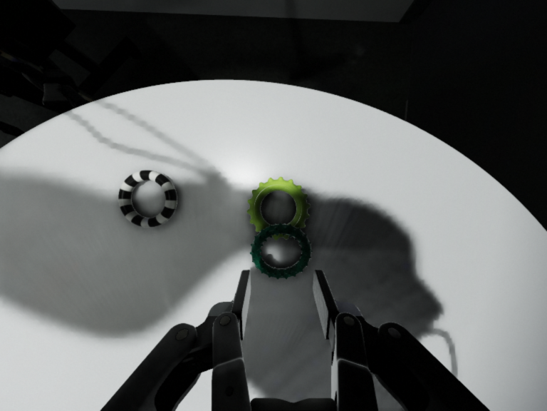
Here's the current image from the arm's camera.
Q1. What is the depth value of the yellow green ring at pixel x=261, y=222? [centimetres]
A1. 17.5

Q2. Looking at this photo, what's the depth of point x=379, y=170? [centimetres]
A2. 18.2

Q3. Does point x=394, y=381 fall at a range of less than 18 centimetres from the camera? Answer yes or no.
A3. yes

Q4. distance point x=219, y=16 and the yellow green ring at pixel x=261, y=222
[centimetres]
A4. 174.8

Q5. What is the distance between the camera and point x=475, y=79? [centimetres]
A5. 78.3

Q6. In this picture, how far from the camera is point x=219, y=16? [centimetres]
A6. 122.0

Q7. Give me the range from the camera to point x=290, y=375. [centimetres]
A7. 19.2

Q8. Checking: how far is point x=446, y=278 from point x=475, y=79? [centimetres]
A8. 114.8

